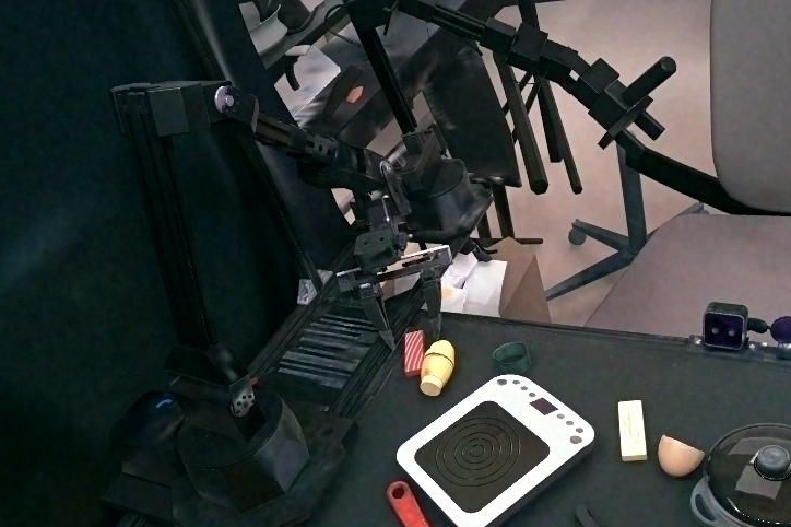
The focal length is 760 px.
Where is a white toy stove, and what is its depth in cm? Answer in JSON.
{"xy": [470, 475], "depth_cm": 79.1}
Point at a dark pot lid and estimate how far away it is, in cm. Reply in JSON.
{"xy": [776, 496], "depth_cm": 64.0}
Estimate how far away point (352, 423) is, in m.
0.90
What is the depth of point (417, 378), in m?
0.97
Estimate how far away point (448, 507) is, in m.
0.77
